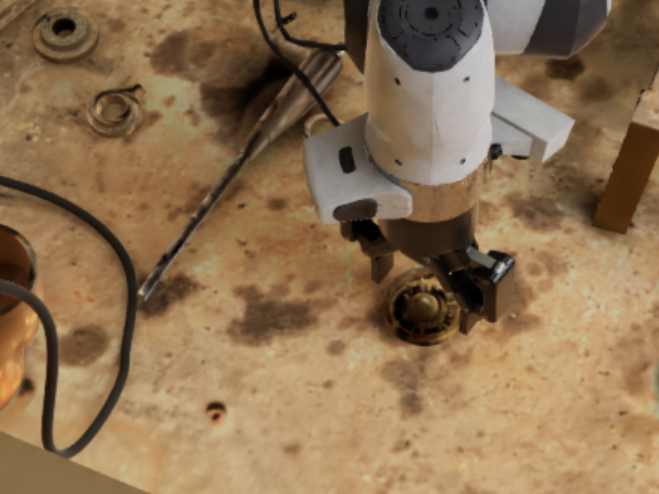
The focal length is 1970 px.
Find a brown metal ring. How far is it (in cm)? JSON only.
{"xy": [121, 127], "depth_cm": 164.9}
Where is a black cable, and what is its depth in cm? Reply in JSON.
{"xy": [52, 341], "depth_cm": 123.1}
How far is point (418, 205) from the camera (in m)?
1.362
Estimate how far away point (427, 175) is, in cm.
133.4
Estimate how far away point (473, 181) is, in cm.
135.8
